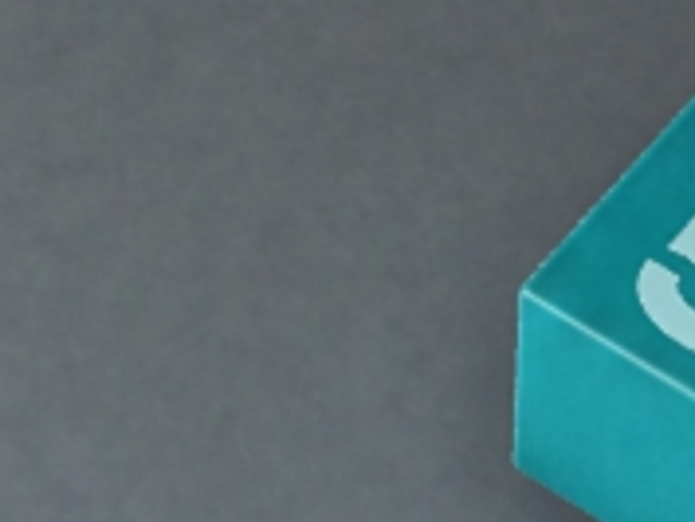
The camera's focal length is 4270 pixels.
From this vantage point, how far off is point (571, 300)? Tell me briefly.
Looking through the camera, point (571, 300) is about 379 mm away.
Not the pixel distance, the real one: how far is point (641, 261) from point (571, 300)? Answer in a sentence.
Taking depth into account, point (641, 261) and point (571, 300) are 8 mm apart.
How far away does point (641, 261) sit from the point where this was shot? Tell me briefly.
The camera is separated from point (641, 261) by 381 mm.
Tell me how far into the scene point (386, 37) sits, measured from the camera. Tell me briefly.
The camera's distance to point (386, 37) comes out to 434 mm.
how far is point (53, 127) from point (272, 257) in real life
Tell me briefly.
The 3D distance between point (272, 257) and point (53, 127) comes to 27 mm.
